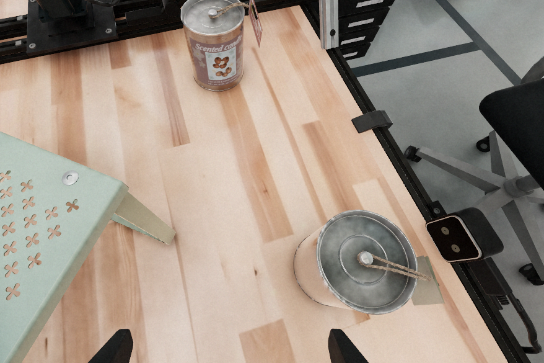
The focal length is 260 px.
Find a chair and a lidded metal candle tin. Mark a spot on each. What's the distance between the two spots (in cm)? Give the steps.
Chair: at (515, 120), depth ≈ 67.4 cm
Lidded metal candle tin: at (218, 75), depth ≈ 34.3 cm
Gap in the image plane ≈ 74.8 cm
Depth gap = 67.4 − 34.3 = 33.1 cm
Distance = √(gap in the image plane² + depth gap²) = √(74.8² + 33.1²) = 81.8 cm
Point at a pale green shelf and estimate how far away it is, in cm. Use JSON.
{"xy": [14, 319], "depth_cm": 12.4}
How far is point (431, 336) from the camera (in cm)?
25.4
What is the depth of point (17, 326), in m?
0.12
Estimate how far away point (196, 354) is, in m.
0.25
